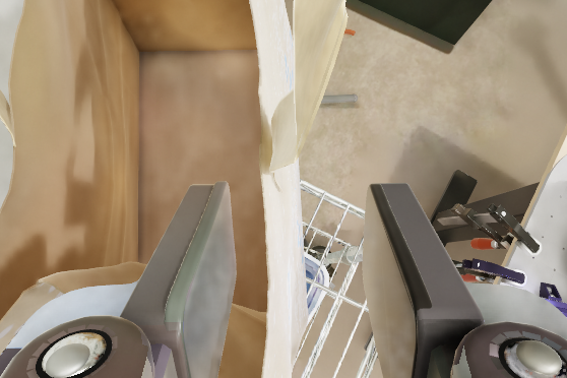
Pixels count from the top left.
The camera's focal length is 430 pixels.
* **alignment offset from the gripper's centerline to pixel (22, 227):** left 10 centimetres and down 3 centimetres
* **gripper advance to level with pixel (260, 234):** 33 centimetres
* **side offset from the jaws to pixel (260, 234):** left 4 centimetres
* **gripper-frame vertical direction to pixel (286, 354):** down
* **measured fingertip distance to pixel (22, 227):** 12 centimetres
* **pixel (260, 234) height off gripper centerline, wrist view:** down 20 centimetres
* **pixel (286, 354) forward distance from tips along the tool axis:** 4 centimetres
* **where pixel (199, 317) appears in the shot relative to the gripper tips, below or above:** below
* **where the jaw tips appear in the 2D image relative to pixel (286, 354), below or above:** above
